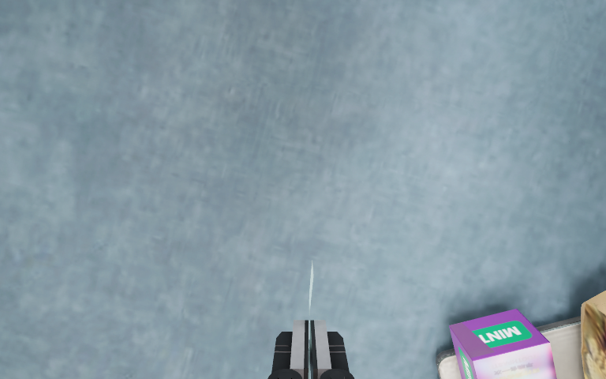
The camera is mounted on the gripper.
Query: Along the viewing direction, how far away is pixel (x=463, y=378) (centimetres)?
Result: Roughly 34.6 cm.
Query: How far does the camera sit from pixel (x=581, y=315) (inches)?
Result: Looks like 13.2 in.
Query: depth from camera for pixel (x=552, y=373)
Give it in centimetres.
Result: It's roughly 30.4 cm from the lens.
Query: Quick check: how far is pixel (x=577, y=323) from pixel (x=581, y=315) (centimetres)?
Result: Around 1.3 cm.
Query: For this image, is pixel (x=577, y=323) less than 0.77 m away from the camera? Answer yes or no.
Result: yes
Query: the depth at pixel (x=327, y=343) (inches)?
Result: Its depth is about 6.7 in.
